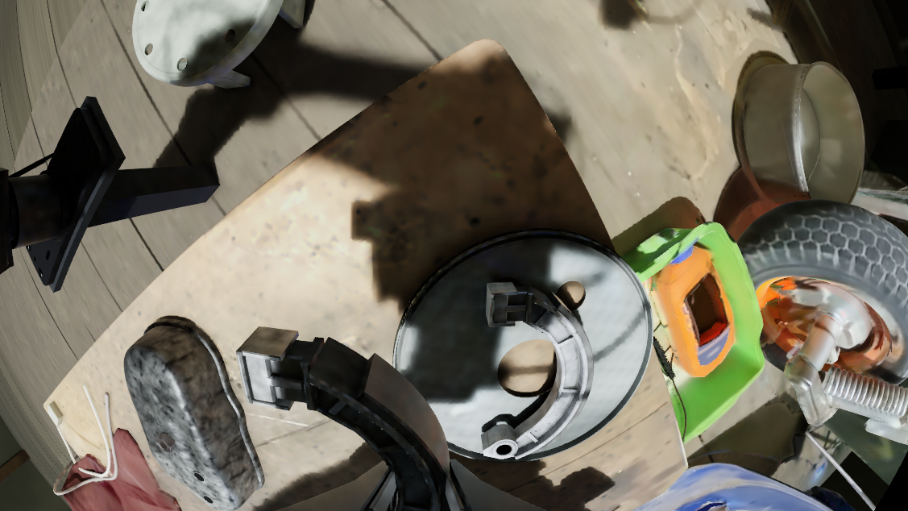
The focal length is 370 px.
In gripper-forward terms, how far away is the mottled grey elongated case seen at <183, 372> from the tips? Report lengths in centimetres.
About 7.9 centimetres
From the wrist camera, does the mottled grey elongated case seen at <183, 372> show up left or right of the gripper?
Left
